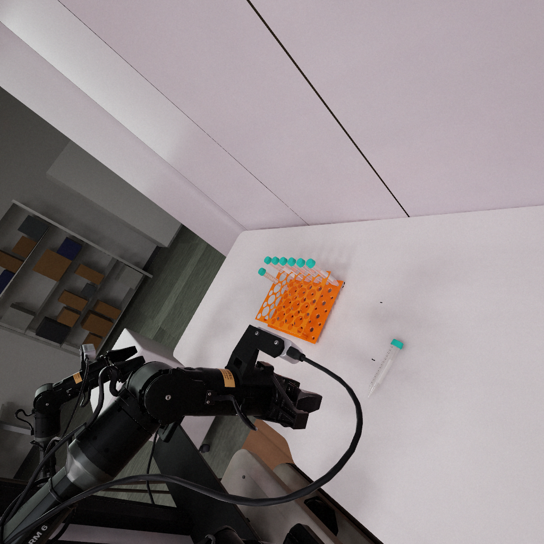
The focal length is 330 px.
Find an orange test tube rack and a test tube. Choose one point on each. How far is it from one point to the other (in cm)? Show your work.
Orange test tube rack: pixel (305, 324), depth ≈ 75.7 cm
Test tube: pixel (379, 379), depth ≈ 60.2 cm
Difference across the image ≈ 14.1 cm
Depth difference = 75.7 − 60.2 = 15.5 cm
Total distance = √(difference across the image² + depth difference²) = √(14.1² + 15.5²) = 21.0 cm
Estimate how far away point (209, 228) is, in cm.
158.7
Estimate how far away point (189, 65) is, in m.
0.695
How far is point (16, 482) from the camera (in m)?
1.250
